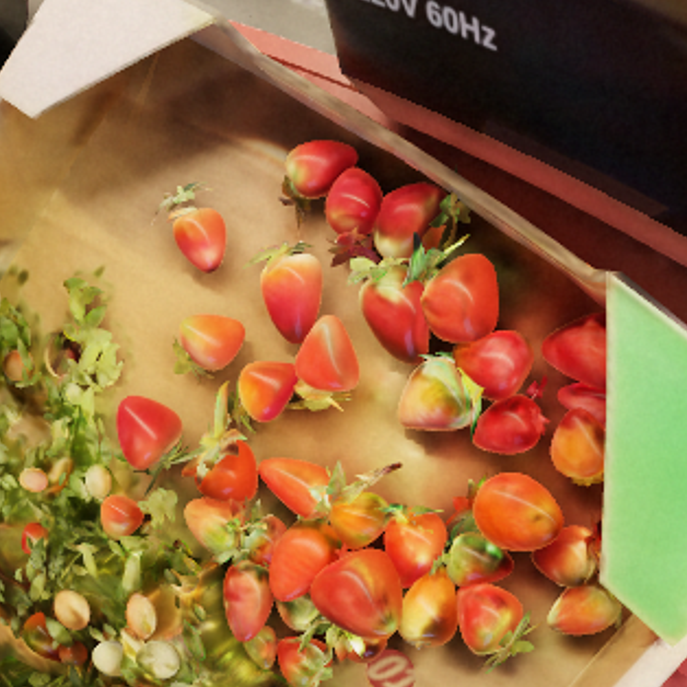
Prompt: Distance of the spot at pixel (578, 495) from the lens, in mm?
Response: 248

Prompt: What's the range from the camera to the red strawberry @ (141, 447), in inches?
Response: 11

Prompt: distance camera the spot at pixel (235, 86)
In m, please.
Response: 0.31

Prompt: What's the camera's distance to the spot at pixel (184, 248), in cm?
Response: 29

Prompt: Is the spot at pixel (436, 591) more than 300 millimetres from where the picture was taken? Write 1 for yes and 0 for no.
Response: 0

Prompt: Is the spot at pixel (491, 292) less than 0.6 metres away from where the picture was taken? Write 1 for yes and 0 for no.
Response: 1

